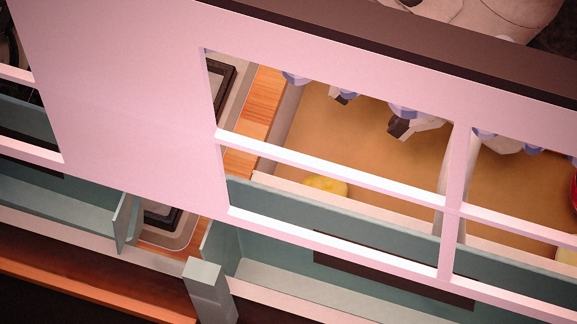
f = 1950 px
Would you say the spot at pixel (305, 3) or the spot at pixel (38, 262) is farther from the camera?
My answer is the spot at pixel (38, 262).
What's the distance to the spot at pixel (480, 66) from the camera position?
Depth: 882 mm.
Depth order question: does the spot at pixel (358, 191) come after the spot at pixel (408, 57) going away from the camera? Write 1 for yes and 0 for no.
1
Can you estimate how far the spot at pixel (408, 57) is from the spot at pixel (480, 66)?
approx 34 mm
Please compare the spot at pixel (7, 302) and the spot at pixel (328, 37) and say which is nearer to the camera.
The spot at pixel (328, 37) is nearer the lens.
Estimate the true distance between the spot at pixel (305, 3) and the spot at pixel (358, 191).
Close to 630 mm.
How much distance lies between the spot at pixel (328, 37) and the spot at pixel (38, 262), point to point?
Looks like 550 mm.
